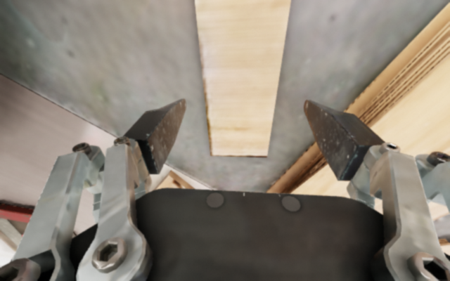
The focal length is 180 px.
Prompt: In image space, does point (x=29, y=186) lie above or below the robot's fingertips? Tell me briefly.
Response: Point (x=29, y=186) appears below the robot's fingertips in the picture.

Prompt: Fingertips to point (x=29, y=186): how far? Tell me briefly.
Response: About 33.4 centimetres.

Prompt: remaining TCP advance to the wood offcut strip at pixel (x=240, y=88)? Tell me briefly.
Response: 2.6 centimetres.

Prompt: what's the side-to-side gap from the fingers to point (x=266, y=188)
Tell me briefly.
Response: 3.9 centimetres right or so.

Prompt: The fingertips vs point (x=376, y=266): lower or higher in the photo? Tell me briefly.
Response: In the photo, the fingertips appear higher than point (x=376, y=266).

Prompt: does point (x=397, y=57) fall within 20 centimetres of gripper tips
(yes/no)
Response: yes

